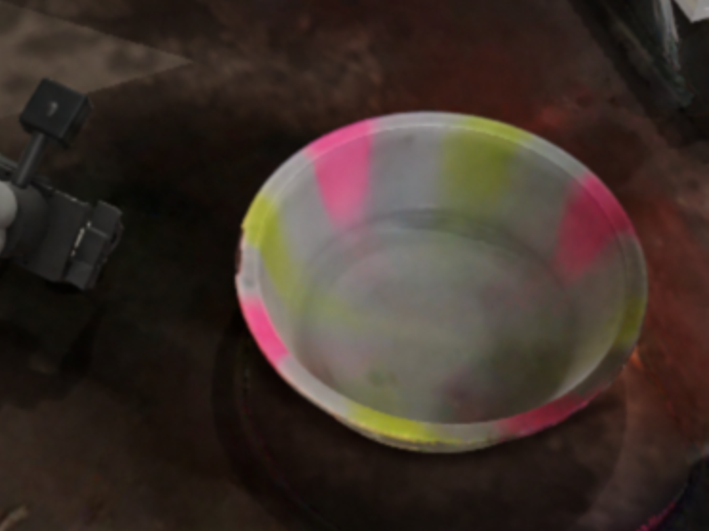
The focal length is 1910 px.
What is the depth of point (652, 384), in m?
1.533
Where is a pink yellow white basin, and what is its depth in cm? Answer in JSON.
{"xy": [432, 319], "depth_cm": 155.6}
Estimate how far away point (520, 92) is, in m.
1.718
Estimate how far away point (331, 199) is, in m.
1.572
